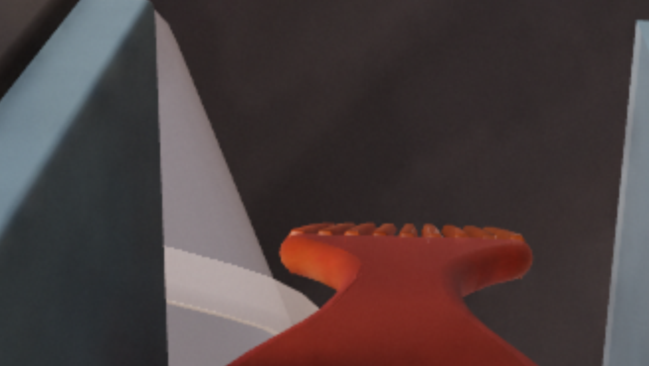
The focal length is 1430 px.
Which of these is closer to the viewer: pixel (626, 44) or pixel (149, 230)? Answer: pixel (149, 230)
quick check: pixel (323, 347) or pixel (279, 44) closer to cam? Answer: pixel (323, 347)
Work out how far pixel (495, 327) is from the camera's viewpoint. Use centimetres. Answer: 34.1
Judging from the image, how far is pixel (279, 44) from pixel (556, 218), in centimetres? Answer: 15.9
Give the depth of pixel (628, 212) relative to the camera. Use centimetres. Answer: 6.3
